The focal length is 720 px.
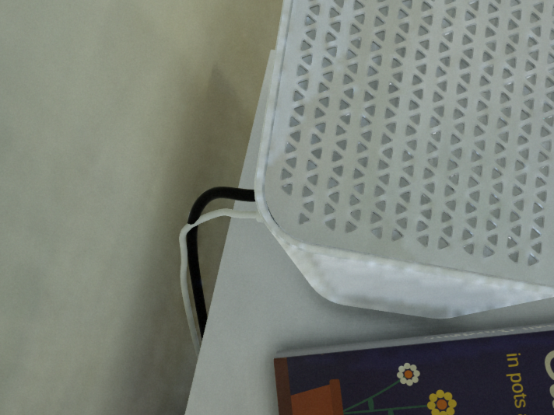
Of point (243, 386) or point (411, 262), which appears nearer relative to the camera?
point (411, 262)

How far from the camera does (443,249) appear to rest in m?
0.203

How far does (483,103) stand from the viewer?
0.699 ft

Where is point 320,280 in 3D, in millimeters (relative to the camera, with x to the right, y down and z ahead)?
(17, 28, 271)

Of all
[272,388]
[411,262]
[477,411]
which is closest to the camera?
[411,262]

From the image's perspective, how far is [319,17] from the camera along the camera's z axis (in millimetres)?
209

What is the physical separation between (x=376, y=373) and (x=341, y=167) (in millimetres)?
187

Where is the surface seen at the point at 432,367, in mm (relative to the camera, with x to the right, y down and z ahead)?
(78, 80, 361)

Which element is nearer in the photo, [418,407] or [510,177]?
[510,177]

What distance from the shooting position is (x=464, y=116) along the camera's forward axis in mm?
211

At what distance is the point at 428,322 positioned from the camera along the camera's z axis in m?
0.391

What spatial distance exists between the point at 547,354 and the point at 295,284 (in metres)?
0.134

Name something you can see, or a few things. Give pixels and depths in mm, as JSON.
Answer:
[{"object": "white router", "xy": [435, 147], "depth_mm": 208}]

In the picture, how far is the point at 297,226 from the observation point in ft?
0.649

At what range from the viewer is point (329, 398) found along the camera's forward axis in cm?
36.1

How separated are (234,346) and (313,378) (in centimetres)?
5.5

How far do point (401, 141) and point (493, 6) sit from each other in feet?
0.171

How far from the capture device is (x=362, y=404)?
359 mm
